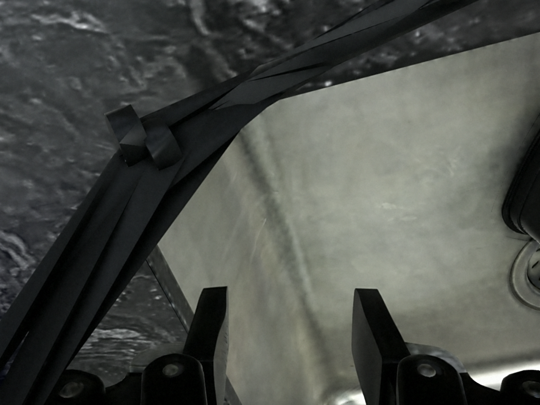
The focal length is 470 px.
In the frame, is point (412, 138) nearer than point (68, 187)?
No

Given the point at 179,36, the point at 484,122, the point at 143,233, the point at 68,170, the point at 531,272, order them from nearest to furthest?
the point at 143,233, the point at 179,36, the point at 68,170, the point at 484,122, the point at 531,272

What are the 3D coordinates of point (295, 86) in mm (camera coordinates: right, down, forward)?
(4, -18, 73)

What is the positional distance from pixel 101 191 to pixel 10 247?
5.57 inches

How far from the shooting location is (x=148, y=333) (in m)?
0.21

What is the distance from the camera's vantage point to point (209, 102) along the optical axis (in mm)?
69

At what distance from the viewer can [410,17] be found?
6.8 centimetres

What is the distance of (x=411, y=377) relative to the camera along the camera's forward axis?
0.09 metres

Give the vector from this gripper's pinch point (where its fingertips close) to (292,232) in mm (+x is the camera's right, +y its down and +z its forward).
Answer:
(11, -11, 221)

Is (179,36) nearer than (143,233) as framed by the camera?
No

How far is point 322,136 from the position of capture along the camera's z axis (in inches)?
12.45

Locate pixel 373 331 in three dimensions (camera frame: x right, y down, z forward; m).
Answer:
(0.025, 0.031, 0.112)

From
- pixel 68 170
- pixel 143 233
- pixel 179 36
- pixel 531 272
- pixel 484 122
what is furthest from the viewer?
pixel 531 272

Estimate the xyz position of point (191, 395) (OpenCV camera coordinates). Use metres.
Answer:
(-0.014, 0.035, 0.085)

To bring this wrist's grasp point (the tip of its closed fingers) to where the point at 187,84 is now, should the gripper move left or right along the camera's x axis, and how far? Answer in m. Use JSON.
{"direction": "left", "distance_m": 0.031}

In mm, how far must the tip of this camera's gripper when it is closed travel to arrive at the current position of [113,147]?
80

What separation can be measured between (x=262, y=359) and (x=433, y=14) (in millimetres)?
283

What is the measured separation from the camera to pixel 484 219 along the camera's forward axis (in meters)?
0.36

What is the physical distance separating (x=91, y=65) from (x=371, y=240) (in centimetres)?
27.4

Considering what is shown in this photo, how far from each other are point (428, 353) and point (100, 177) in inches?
3.33

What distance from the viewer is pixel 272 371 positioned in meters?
0.33

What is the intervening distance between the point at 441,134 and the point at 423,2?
268 millimetres

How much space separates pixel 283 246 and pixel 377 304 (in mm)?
240

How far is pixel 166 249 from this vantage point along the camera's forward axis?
0.690ft

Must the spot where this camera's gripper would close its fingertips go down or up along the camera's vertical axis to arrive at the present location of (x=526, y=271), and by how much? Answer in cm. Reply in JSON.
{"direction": "down", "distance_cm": 2.4}

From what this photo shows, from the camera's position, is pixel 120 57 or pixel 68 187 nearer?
pixel 120 57

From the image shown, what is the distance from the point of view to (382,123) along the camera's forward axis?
1.021 feet
